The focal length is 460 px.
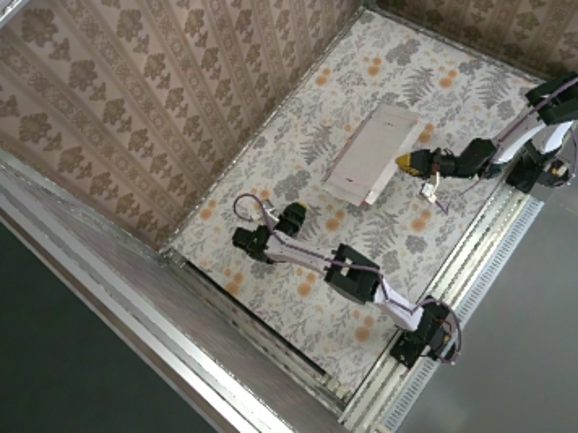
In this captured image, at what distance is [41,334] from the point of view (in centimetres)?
225.3

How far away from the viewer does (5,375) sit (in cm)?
220.8

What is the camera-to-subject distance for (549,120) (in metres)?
1.041

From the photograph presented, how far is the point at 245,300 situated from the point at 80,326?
1270 mm

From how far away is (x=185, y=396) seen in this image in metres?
0.440

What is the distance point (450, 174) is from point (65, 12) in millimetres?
953

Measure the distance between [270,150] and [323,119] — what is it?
0.686 ft

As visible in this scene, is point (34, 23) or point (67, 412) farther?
point (67, 412)

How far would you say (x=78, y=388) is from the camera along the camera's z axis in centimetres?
214.6

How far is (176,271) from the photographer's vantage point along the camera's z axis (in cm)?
150.4

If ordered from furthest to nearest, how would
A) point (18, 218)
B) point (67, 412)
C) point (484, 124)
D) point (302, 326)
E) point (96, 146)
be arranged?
1. point (67, 412)
2. point (484, 124)
3. point (302, 326)
4. point (96, 146)
5. point (18, 218)

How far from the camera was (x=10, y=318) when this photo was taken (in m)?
2.301

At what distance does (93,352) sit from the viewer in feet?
7.195

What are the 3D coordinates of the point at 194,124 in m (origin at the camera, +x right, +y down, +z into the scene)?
(-0.271, -0.262, 1.287)

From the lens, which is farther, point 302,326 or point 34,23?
point 302,326

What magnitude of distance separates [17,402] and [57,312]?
44.2 cm

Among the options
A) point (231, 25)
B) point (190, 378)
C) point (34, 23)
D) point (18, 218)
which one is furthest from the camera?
point (231, 25)

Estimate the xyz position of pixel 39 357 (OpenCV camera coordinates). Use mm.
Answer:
(-1221, 688, 2217)

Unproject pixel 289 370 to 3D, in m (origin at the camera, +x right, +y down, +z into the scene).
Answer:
(-0.002, 0.447, 1.371)

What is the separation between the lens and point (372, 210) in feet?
4.725

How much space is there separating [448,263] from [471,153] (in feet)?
1.169

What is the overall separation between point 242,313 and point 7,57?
3.136 ft

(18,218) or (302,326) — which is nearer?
(18,218)
